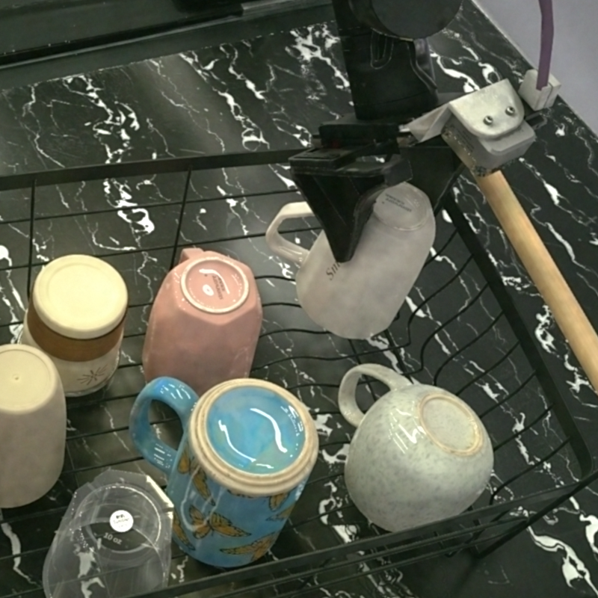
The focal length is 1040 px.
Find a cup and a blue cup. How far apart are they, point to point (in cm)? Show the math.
Cup: at (88, 309), depth ≈ 72.3 cm
Blue cup: at (246, 486), depth ≈ 63.9 cm
Difference in the image plane ≈ 15.4 cm
Depth difference = 72.3 - 63.9 = 8.4 cm
Distance = √(difference in the image plane² + depth difference²) = √(15.4² + 8.4²) = 17.5 cm
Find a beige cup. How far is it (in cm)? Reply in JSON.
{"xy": [22, 380], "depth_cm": 65.3}
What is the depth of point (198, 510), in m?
0.68
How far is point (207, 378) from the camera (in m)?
0.75
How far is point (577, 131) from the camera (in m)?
1.15
